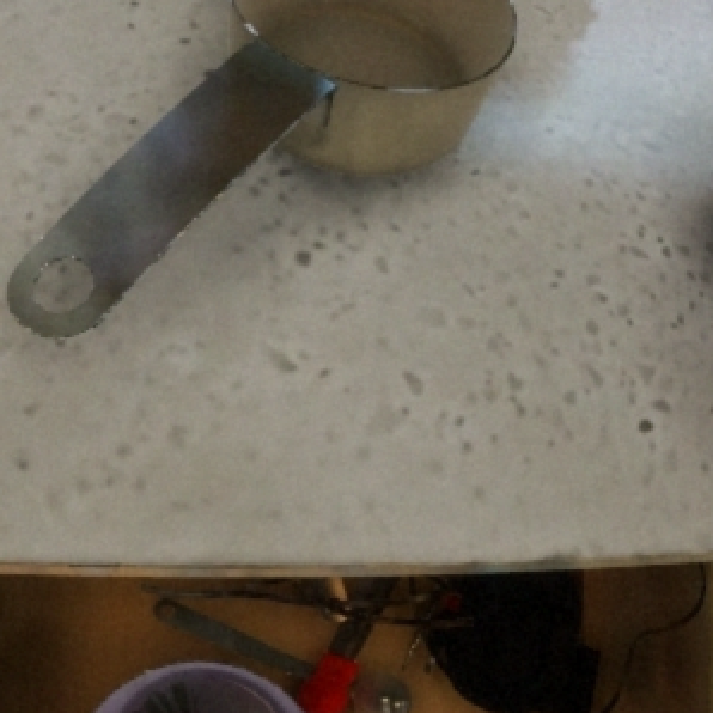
The small red measuring spoon located at (333, 680) and point (702, 204): which one is nearer to the camera? point (702, 204)
If I'm looking through this camera, how far away is point (75, 424)? approx. 11.5 centimeters
Give me the range from the camera to point (87, 70). approx. 14.2 centimeters
